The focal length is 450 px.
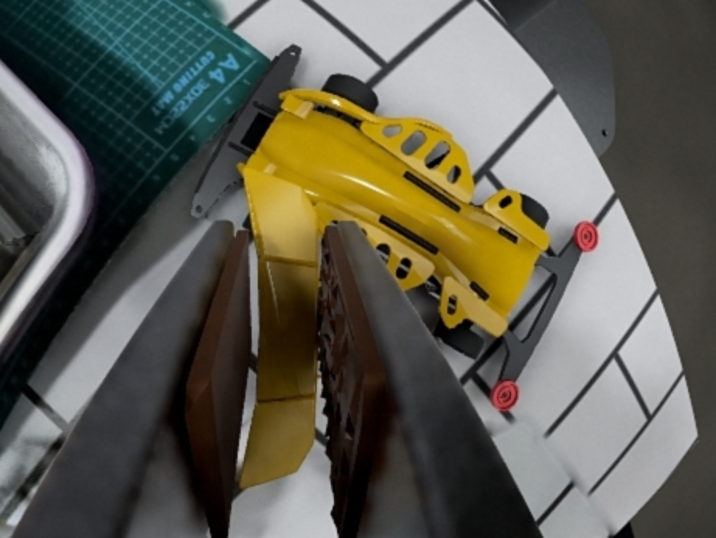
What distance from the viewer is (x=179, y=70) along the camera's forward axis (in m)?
0.157

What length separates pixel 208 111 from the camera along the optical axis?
6.30 inches

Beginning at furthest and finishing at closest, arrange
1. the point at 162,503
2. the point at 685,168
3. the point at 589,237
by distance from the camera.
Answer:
the point at 685,168
the point at 589,237
the point at 162,503

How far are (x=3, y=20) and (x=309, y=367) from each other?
0.202 metres

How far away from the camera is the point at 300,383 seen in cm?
8.6

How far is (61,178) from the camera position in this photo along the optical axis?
126mm

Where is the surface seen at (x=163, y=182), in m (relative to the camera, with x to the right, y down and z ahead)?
(-0.071, -0.034, 0.157)

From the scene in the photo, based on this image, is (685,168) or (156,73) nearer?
(156,73)

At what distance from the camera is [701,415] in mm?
1211

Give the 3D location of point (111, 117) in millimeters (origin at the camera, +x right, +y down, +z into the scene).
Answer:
(-92, -62, 152)

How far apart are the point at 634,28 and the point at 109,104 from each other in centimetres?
149.6

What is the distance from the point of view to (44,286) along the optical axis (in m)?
0.148

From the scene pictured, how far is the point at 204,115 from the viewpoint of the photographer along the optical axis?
16.0 cm

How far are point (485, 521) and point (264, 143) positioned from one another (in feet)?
0.482

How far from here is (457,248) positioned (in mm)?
151

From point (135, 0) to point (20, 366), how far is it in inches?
6.34

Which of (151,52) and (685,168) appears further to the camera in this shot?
(685,168)
